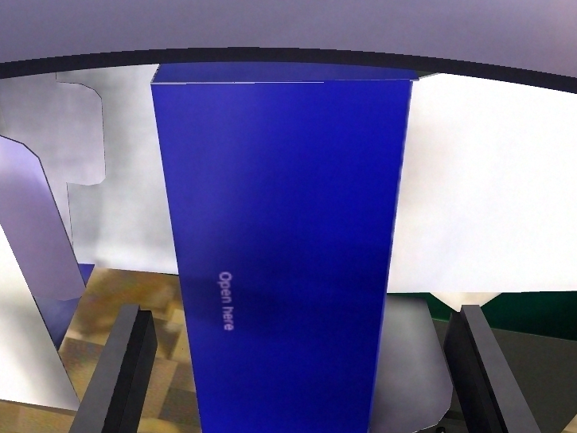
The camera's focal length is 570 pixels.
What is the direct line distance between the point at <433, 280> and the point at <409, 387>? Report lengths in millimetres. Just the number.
54
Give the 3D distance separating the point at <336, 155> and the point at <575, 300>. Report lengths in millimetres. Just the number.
289
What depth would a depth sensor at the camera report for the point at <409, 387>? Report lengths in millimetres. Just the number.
207
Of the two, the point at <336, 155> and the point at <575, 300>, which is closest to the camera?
point at <336, 155>
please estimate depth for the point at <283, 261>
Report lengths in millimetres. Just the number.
145
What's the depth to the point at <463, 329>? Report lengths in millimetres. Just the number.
128
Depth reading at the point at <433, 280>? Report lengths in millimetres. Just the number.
244
